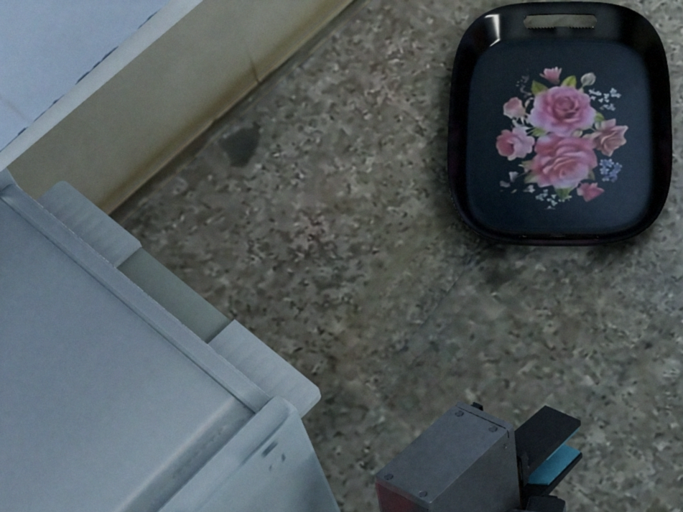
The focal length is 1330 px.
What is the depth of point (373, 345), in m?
1.199
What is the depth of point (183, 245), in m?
1.260
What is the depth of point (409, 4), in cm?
137.3
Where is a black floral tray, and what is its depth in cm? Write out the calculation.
Position in the image: (559, 138)
Endpoints: (448, 123), (671, 123)
Apparent size = 671 - 448 = 223 px
Physical size ≈ 21.2 cm
Distance = focal length * physical size / apparent size = 1330 * 21.2 / 223 = 126.4 cm
